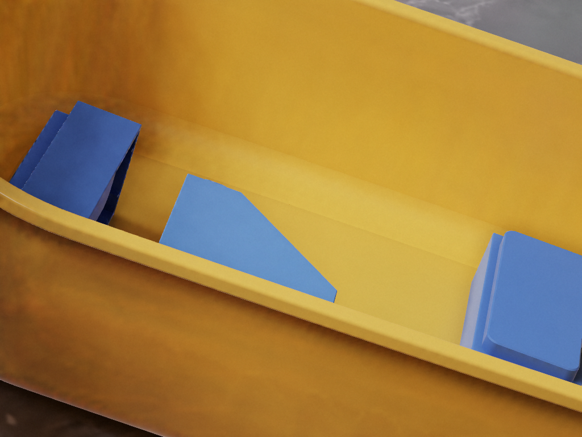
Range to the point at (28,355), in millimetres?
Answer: 516 millimetres
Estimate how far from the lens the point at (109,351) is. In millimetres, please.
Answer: 509 millimetres
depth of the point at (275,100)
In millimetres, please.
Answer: 638 millimetres
